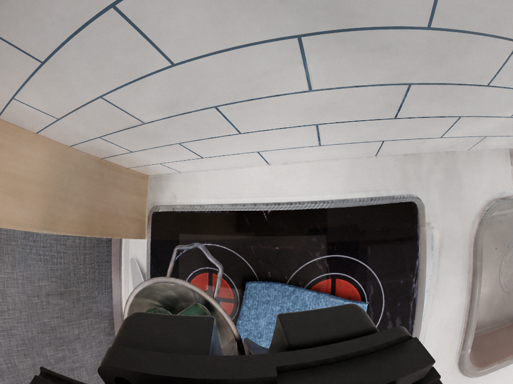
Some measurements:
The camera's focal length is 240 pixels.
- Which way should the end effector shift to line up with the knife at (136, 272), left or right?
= left
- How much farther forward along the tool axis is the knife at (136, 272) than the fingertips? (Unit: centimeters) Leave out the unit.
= 11.7
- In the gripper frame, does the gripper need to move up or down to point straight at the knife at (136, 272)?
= down
